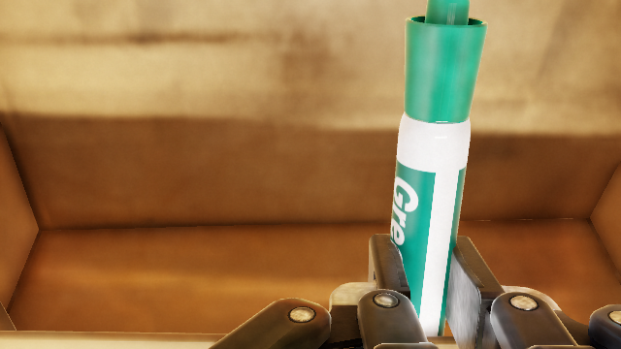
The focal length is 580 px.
Does the gap between the lens and the green marker seen at (440, 189) exceed 3 in? (yes/no) Answer: Yes.
Which is farther out, the spot at (416, 66) or the spot at (318, 201)? Answer: The spot at (318, 201).
Less than 9.4 in between the lens and the spot at (244, 106)? (yes/no) Answer: No.
How far away from the viewer does the spot at (147, 138) sit? Answer: ~12.4 in.
